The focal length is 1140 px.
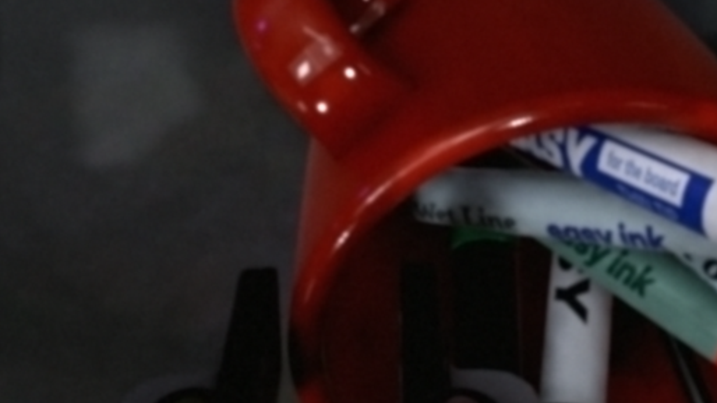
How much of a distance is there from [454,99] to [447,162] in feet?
0.037

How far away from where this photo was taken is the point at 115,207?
0.856 ft

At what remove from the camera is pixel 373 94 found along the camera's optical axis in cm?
17.4

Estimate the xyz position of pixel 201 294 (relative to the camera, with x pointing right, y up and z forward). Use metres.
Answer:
(-0.038, -0.023, 0.277)

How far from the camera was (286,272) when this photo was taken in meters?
0.275

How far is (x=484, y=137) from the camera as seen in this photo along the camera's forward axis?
160 millimetres

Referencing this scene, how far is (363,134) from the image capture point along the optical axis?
17.8 centimetres

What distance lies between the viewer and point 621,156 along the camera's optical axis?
0.168 meters

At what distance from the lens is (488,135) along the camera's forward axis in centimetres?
16.0

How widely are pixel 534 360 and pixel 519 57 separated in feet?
0.283

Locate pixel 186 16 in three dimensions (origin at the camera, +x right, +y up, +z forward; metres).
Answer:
(-0.035, 0.038, 0.234)

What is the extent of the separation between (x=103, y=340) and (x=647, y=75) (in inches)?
6.61

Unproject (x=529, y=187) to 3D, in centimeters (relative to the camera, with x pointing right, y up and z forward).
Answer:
(2.9, 0.2, 19.3)

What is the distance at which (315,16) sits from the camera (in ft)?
0.570

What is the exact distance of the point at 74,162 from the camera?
253 millimetres
